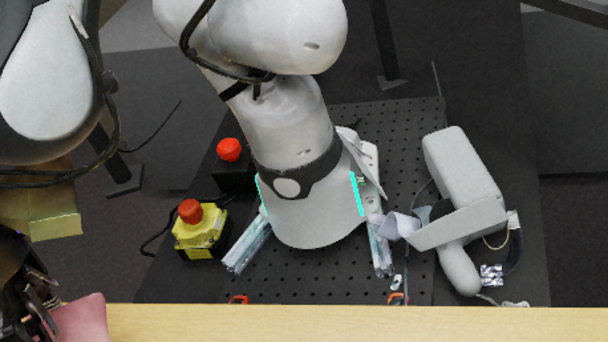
(1) Estimate depth: the grey rounded cylinder at column 466, row 275.
Solution: ~74.9 centimetres
(2) What's the depth of the light grey box in this frame?
Solution: ~83.9 centimetres
(3) The emergency stop at column 210, row 237 — how wide is it in reality?
Solution: ~8.2 centimetres
(4) What is the Euclidean distance between the light grey box at column 449, row 167 and the emergency stop at column 210, row 237?
Solution: ~37.8 centimetres
